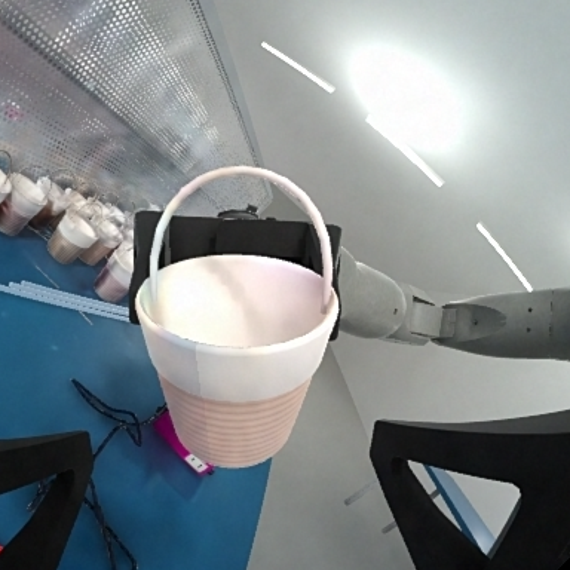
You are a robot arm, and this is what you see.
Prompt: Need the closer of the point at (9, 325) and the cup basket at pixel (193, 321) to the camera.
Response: the cup basket at pixel (193, 321)

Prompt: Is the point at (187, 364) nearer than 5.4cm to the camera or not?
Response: no

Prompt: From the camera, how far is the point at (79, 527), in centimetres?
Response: approximately 18.9cm

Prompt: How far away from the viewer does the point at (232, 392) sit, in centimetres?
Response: approximately 9.8cm

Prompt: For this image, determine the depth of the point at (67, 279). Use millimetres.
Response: approximately 449mm

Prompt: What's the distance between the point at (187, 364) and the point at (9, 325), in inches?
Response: approximately 13.0in

